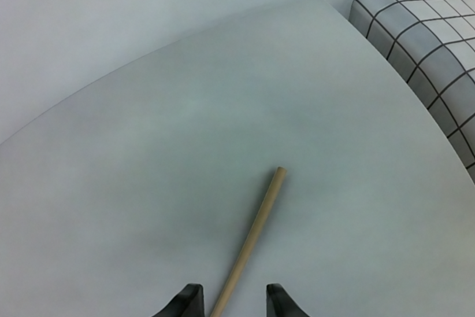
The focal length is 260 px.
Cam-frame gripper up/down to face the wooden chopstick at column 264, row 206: up
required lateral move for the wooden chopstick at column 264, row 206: right
